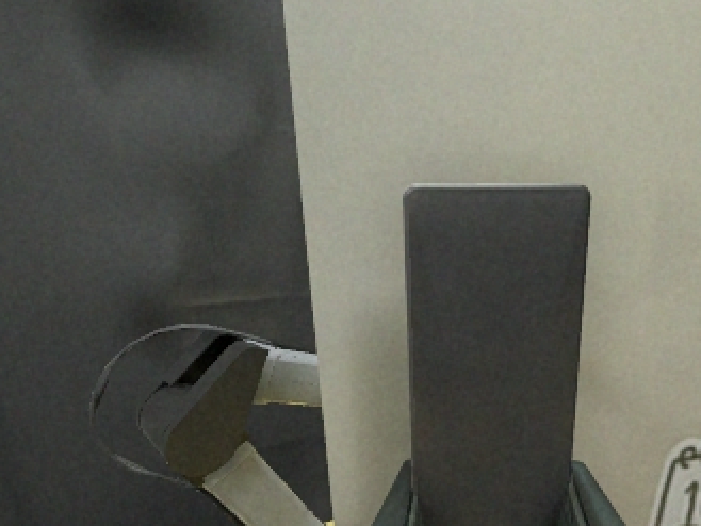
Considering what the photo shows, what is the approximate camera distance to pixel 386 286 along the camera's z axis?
0.370 feet

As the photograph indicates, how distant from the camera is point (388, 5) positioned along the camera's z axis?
104 millimetres

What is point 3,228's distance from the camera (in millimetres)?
1105

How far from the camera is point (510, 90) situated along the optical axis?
0.103 meters

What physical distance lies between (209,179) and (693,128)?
3.535 feet

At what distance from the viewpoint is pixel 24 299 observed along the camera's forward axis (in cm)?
112.3

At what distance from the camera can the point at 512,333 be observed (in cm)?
7.7

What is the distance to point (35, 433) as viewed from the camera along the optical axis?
1.170m

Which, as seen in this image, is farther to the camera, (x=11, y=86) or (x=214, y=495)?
(x=11, y=86)

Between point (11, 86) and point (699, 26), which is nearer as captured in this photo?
point (699, 26)

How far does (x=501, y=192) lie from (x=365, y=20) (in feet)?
0.167

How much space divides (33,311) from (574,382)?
122.3cm

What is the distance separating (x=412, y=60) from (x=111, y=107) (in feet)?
3.708

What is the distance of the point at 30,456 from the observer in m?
1.181

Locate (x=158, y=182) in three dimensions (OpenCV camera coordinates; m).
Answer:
(-0.338, -0.143, 1.101)

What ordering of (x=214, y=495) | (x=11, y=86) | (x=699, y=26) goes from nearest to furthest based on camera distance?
(x=699, y=26), (x=214, y=495), (x=11, y=86)

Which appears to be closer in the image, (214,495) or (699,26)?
(699,26)

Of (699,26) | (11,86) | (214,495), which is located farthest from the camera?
(11,86)

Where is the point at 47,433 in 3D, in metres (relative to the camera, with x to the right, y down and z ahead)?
(-0.590, 0.367, 1.167)

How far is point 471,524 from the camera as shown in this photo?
8.4 cm

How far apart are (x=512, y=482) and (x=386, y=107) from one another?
0.078 metres

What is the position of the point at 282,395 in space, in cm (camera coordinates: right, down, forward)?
(-5.9, 13.8, 52.1)

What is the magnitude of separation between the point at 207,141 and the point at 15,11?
0.350 metres
